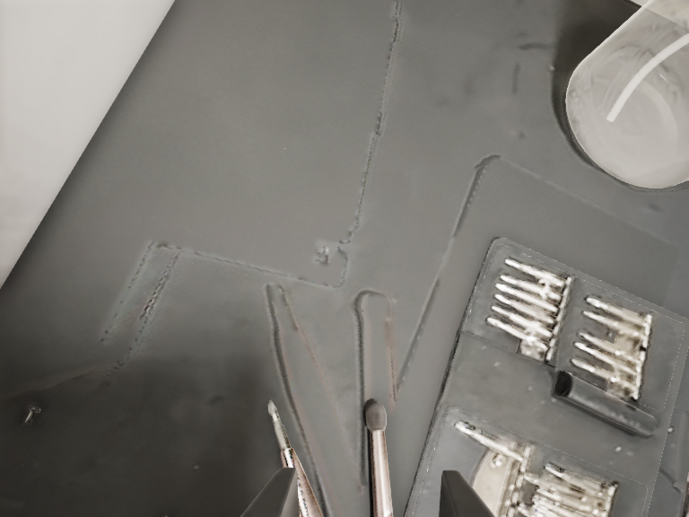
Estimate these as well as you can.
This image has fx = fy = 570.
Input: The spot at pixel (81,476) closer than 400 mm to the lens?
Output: Yes
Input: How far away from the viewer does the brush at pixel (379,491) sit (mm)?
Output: Looks like 211 mm.
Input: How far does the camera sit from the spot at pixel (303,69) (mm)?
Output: 259 mm from the camera.
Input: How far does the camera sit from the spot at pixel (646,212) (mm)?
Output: Roughly 285 mm.
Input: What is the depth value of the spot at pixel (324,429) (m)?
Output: 0.219 m, roughly.
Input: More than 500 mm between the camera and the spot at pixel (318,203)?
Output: No
